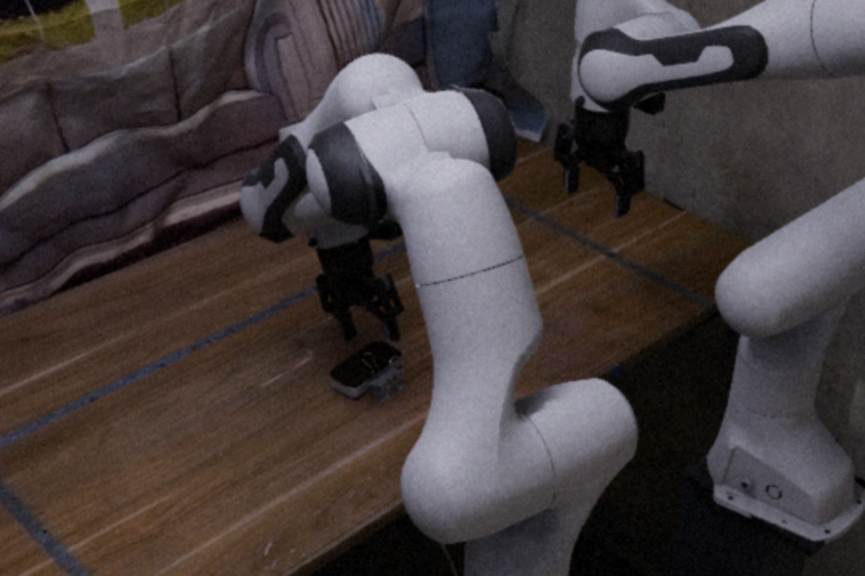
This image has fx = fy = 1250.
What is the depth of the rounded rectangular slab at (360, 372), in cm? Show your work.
Real size ≈ 11.5 cm
Edges: (335, 391), (394, 347)
Size in the image = √((394 − 335)² + (391 − 347)²) = 74 px
Distance = focal length × real size / size in the image = 1250 × 11.5 / 74 = 194.3 cm
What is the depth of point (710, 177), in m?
2.274
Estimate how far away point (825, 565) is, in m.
2.419
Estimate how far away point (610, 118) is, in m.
1.645
